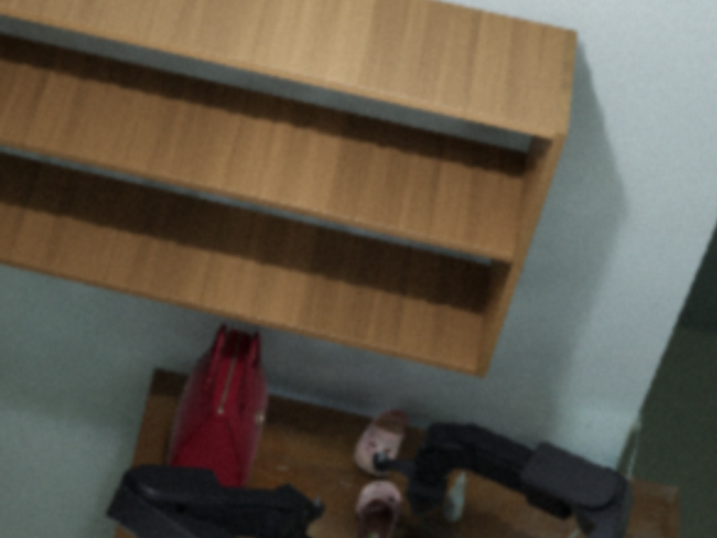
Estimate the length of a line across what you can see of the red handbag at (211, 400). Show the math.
Actual size ≈ 15.9 cm
Edges: (181, 393), (264, 414)
Apparent size = √((264 - 181)² + (414 - 393)²) = 86 px
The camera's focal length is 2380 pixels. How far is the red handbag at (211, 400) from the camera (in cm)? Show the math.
Distance = focal length · actual size / apparent size = 2380 · 15.9 / 86 = 440.0 cm
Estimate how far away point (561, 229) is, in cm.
426.4
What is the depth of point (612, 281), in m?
4.32
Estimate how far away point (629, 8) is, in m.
3.92
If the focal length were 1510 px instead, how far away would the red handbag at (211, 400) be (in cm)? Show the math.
Distance = focal length · actual size / apparent size = 1510 · 15.9 / 86 = 279.2 cm
